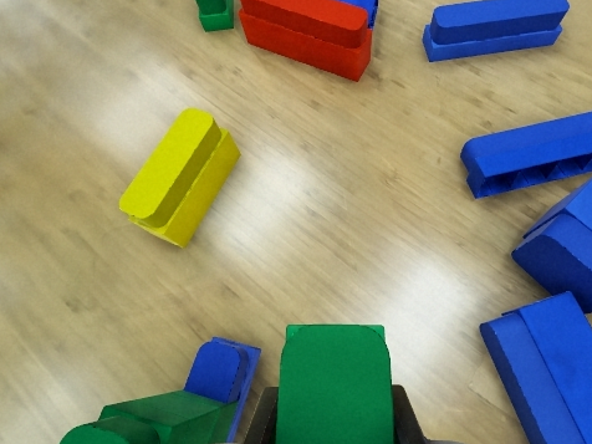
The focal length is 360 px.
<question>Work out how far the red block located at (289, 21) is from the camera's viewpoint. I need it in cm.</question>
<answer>31.9</answer>
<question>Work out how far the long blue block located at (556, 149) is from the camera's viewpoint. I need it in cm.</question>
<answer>25.7</answer>
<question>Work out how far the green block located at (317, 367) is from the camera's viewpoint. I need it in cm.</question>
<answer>9.4</answer>
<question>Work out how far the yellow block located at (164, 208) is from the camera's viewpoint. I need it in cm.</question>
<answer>26.6</answer>
